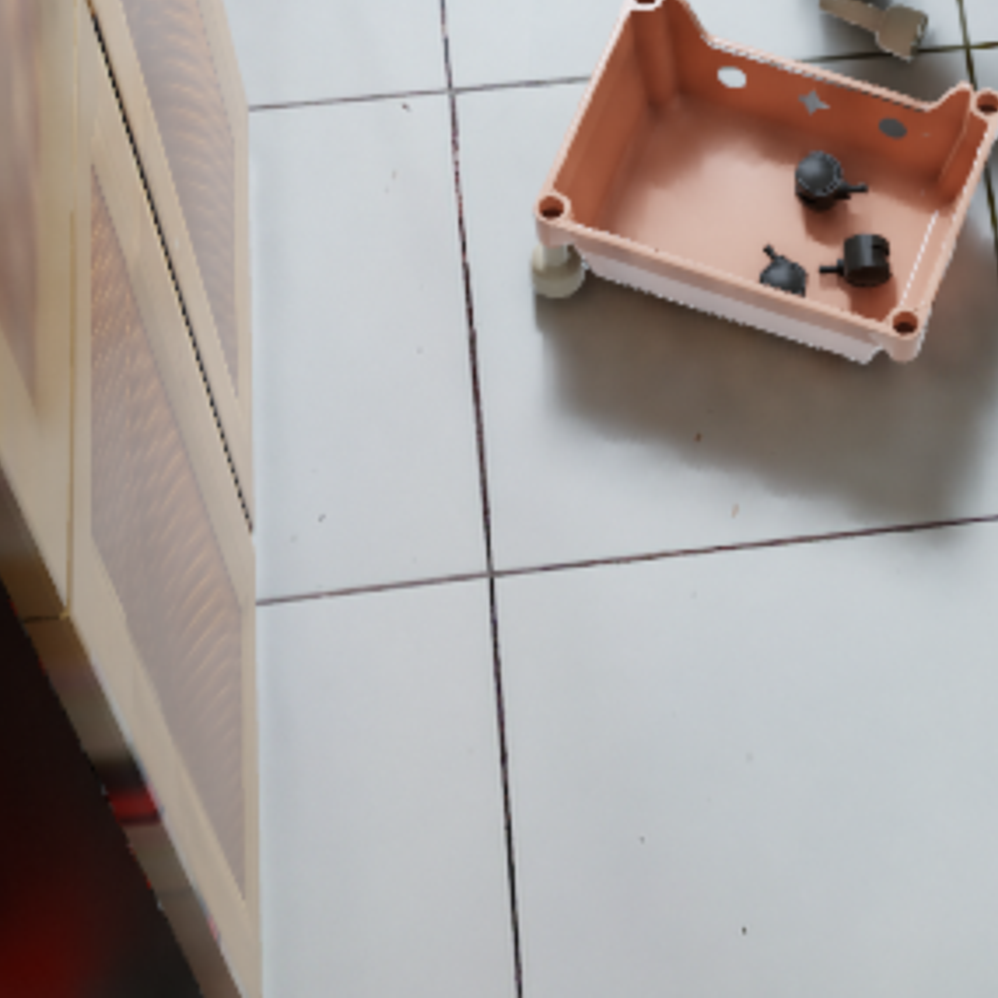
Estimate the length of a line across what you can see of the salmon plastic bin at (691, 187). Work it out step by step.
Real size ≈ 30.4 cm
Edge pixels: (578, 112), (959, 236)
Apparent size = √((959 − 578)² + (236 − 112)²) = 401 px
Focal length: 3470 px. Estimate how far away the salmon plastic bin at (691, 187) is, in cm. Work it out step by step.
Depth = focal length × real size / apparent size = 3470 × 30.4 / 401 = 263.1 cm
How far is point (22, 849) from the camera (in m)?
1.874
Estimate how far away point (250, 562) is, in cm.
240.5
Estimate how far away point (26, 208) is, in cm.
157.8
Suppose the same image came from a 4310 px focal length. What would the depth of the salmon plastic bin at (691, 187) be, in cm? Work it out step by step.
Depth = focal length × real size / apparent size = 4310 × 30.4 / 401 = 326.7 cm
